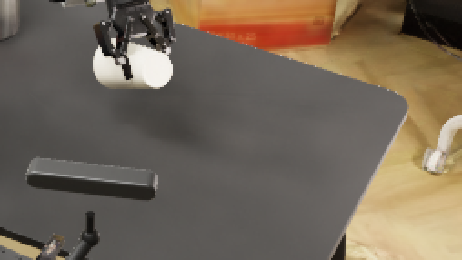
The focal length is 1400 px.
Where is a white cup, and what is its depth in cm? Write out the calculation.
Position in the image: (148, 70)
Edge pixels: (132, 44), (132, 88)
Span in the image = 88 - 44 = 44 px
Physical span ≈ 7.6 cm
Distance = focal length × physical span / span in the image = 1400 × 7.6 / 44 = 241.8 cm
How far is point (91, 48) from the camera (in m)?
2.676
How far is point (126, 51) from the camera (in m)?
2.336
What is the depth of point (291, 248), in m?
2.312
